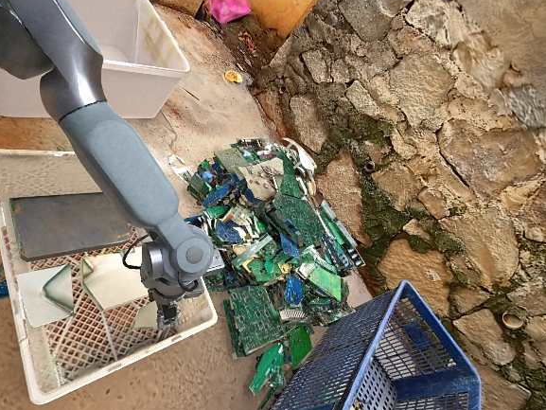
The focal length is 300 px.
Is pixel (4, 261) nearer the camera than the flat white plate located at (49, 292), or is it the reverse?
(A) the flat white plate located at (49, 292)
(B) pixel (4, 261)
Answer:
(B) pixel (4, 261)
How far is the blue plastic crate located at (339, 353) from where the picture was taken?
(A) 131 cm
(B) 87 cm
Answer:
(B) 87 cm
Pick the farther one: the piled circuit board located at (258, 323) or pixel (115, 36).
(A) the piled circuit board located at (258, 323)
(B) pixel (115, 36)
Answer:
(B) pixel (115, 36)
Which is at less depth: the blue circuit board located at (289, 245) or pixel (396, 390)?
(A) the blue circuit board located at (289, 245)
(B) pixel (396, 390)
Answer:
(A) the blue circuit board located at (289, 245)
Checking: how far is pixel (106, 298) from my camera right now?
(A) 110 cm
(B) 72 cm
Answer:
(B) 72 cm
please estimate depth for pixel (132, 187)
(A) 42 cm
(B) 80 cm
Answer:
(A) 42 cm
